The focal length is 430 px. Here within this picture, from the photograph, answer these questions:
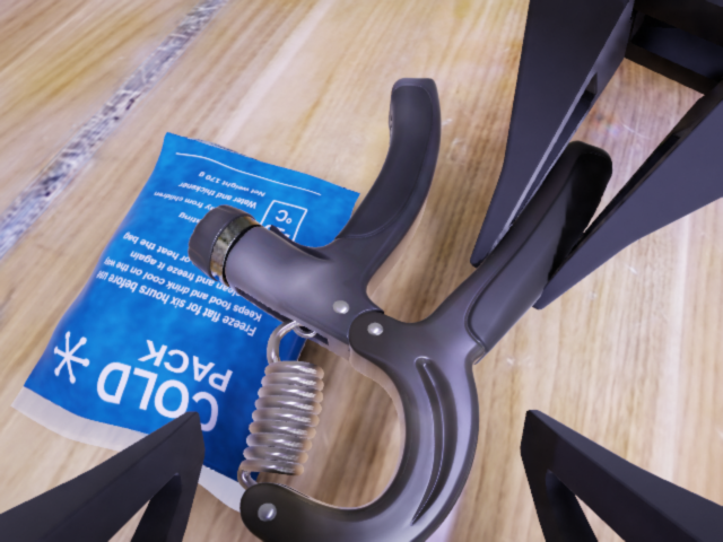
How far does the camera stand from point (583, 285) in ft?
0.780

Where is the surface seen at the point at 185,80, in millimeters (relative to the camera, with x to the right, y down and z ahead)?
(-124, -134, 306)

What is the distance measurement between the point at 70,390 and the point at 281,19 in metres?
0.297

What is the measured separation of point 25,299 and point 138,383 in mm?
89

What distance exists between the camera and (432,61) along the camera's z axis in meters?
0.321

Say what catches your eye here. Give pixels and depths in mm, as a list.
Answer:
- black grip strengthener (449, 430): 104 mm

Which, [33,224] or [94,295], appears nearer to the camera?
[94,295]

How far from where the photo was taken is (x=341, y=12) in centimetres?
34.6

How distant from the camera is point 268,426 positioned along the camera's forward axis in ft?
0.341

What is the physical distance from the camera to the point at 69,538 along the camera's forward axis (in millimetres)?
63

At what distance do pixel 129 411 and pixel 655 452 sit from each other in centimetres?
23.9

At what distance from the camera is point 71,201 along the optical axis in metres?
0.256

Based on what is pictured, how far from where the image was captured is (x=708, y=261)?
0.247 m

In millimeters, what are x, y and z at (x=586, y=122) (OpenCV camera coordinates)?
(154, -101, 296)

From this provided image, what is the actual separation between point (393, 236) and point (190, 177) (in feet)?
0.547

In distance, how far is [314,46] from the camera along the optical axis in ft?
1.069

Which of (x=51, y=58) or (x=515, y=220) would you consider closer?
(x=515, y=220)

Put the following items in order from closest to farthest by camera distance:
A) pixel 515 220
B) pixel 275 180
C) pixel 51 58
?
pixel 515 220 → pixel 275 180 → pixel 51 58
